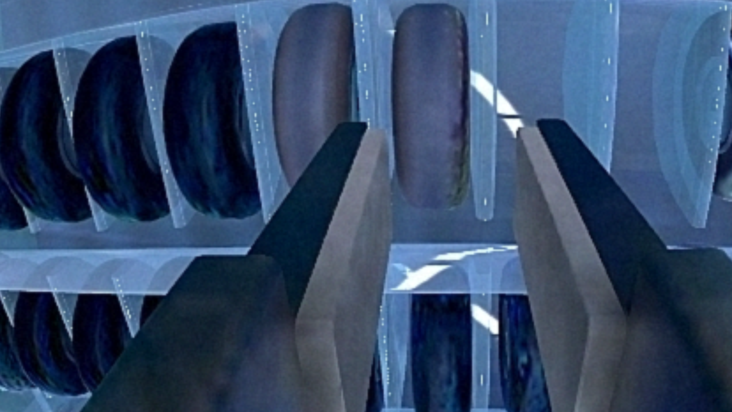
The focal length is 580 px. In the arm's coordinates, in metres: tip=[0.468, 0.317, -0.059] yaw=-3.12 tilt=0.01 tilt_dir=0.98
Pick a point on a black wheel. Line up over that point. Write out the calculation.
Black wheel: pixel (442, 161)
Going straight down, the gripper lands at: (451, 146)
Offset right in the picture ~ -0.001 m
Offset up in the picture ~ -0.003 m
Picture right, in the arm's axes = (cos(yaw), sin(yaw)) = (cos(-3.12), sin(-3.12)) = (-1.000, -0.022)
Picture up, in the arm's axes = (-sin(yaw), cos(yaw)) = (0.022, -1.000)
Move = offset right * picture right + offset up * picture up = -0.001 * (-1.000, -0.022) + (-0.003) * (0.022, -1.000) = (0.001, 0.003) m
Goal = tip + move = (0.468, 0.317) + (0.001, 0.003) = (0.469, 0.320) m
Distance to move = sqrt(0.001**2 + 0.003**2) = 0.003 m
Lined up already (within 0.02 m)? 0.003 < 0.02, so yes
